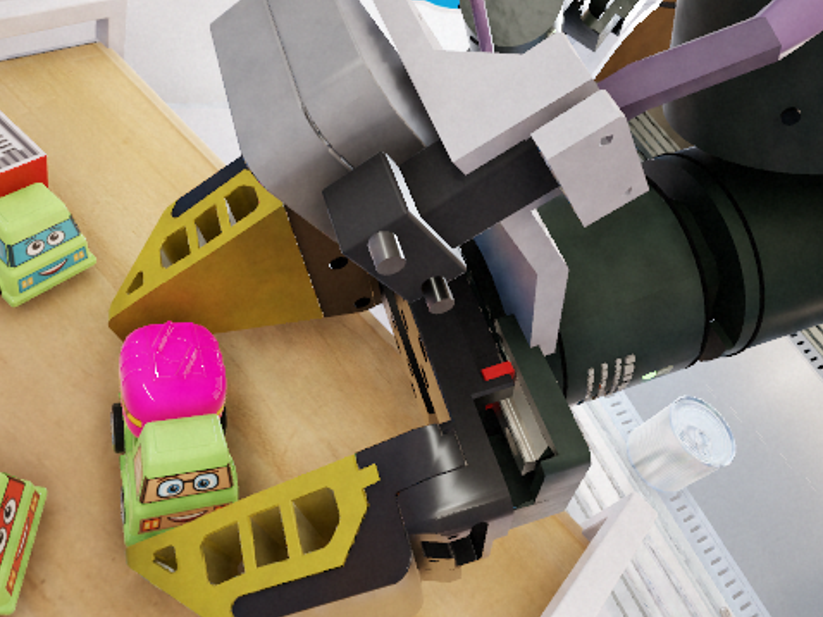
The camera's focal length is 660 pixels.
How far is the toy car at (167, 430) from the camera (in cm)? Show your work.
Actual span ≈ 3.1 cm
Edges: (112, 437), (227, 424)
Apparent span = √((227 - 112)² + (437 - 424)²) = 116 px
Distance from the camera = focal length × actual span / apparent span = 660 × 3.1 / 116 = 17.6 cm
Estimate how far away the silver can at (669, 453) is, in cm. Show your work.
Actual span ≈ 10.5 cm
Edges: (637, 475), (722, 418)
Apparent span = √((722 - 637)² + (475 - 418)²) = 102 px
Distance from the camera = focal length × actual span / apparent span = 660 × 10.5 / 102 = 67.9 cm
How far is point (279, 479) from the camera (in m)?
0.197
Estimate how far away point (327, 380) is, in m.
0.224
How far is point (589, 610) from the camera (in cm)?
18.0
